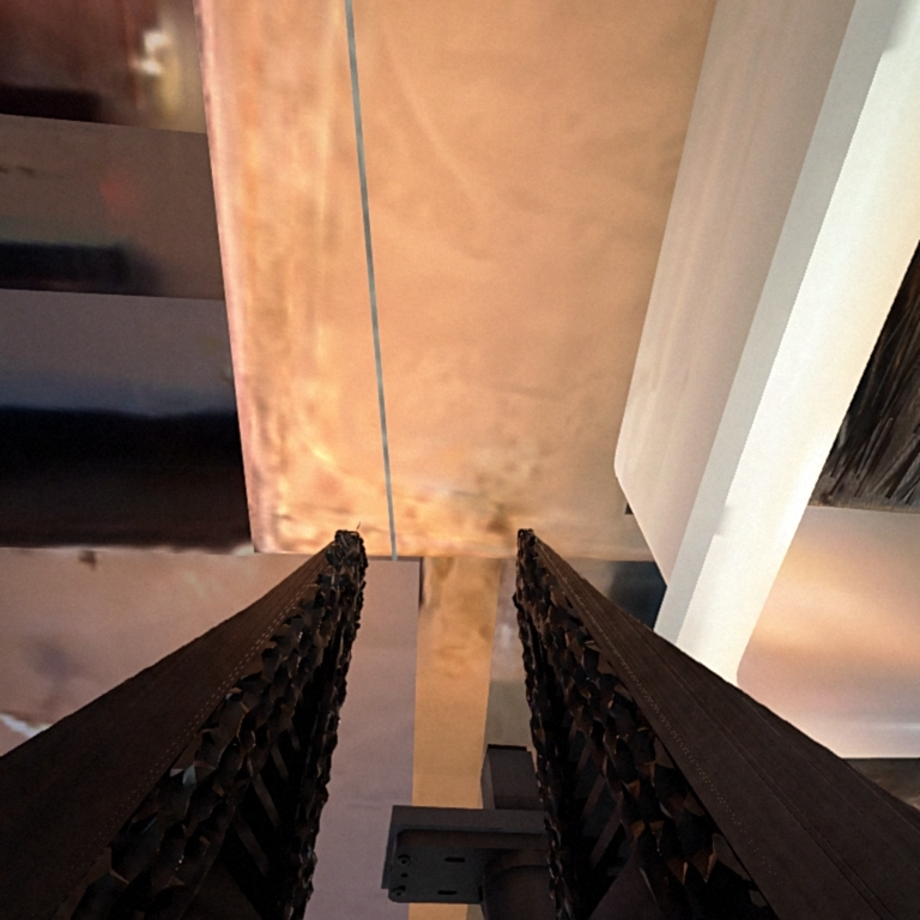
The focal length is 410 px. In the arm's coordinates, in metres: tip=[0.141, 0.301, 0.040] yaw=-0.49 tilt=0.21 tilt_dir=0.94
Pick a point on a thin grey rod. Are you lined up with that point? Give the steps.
Thin grey rod: pixel (349, 34)
Going straight down, the gripper lands at: (437, 431)
Error right in the picture ≈ -0.034 m
Error up in the picture ≈ 0.154 m
Picture right, in the arm's axes = (cos(yaw), sin(yaw)) = (cos(-0.49), sin(-0.49)) = (0.882, -0.471)
Picture up, in the arm's axes = (-sin(yaw), cos(yaw)) = (0.471, 0.882)
Move = error right · picture right + error up · picture up = -0.034 · (0.882, -0.471) + 0.154 · (0.471, 0.882) = (0.043, 0.152) m
New position = tip + move = (0.141, 0.301) + (0.043, 0.152) = (0.184, 0.453) m
Distance to move = √(0.043² + 0.152²) = 0.158 m
Lined up (within 0.02 m)? 0.158 ≥ 0.02, so no
